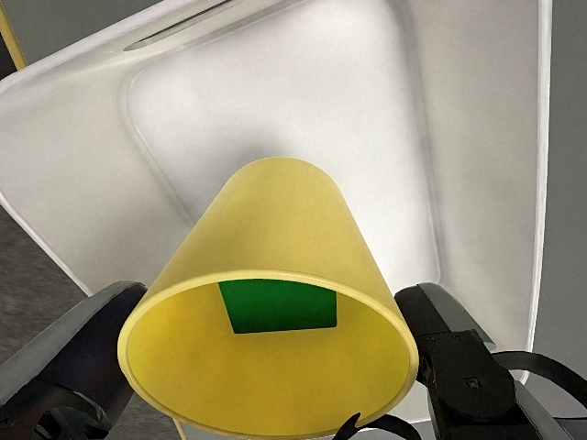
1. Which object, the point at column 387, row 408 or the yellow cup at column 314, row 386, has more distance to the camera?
yellow cup at column 314, row 386
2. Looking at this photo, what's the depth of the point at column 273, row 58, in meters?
0.186
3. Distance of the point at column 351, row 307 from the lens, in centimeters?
12.5
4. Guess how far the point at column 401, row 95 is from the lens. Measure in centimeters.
19.7
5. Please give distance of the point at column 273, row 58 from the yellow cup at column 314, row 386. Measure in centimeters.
16.8
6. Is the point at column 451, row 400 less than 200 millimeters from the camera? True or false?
True
